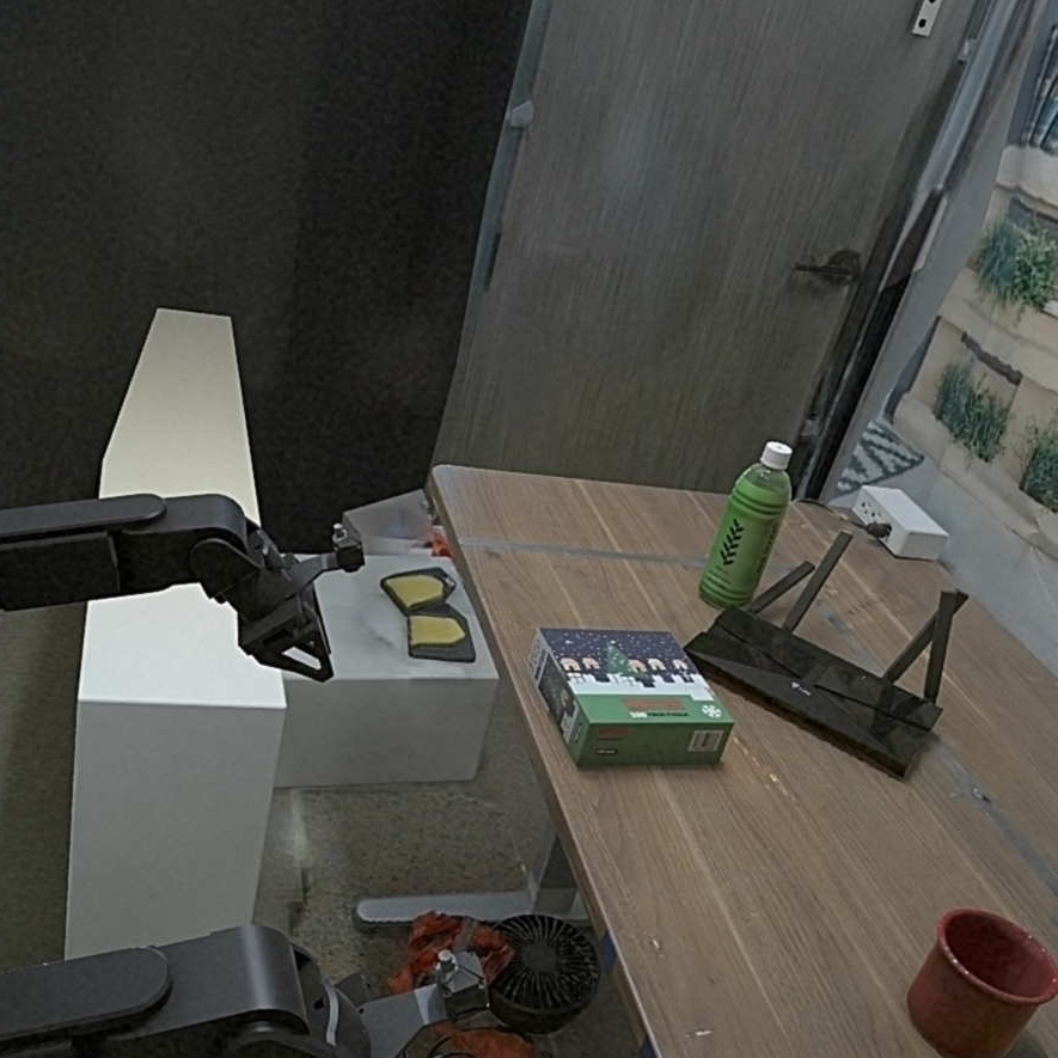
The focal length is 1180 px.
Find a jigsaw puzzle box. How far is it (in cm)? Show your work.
Position in the image: (652, 678)
Edge pixels: (540, 697), (717, 697)
Apparent size = 717 - 540 = 177 px
Real size ≈ 17.5 cm
Depth = focal length · real size / apparent size = 1180 · 17.5 / 177 = 116.7 cm
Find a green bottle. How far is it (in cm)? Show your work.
Position in the image: (747, 552)
Edge pixels: (718, 607), (772, 468)
Apparent size = √((772 - 718)² + (607 - 468)²) = 149 px
Real size ≈ 18.2 cm
Depth = focal length · real size / apparent size = 1180 · 18.2 / 149 = 144.1 cm
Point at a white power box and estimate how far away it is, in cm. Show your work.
Position in the image: (912, 533)
Edge pixels: (860, 489), (935, 559)
Apparent size = √((935 - 860)² + (559 - 489)²) = 103 px
Real size ≈ 15.5 cm
Depth = focal length · real size / apparent size = 1180 · 15.5 / 103 = 177.6 cm
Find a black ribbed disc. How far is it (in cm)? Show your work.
Position in the image: (551, 966)
Edge pixels: (540, 1033), (547, 915)
Apparent size = √((547 - 540)² + (1033 - 915)²) = 118 px
Real size ≈ 20.6 cm
Depth = focal length · real size / apparent size = 1180 · 20.6 / 118 = 206.0 cm
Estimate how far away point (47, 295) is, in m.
2.560
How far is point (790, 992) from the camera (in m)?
0.935
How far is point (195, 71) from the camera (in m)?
2.374
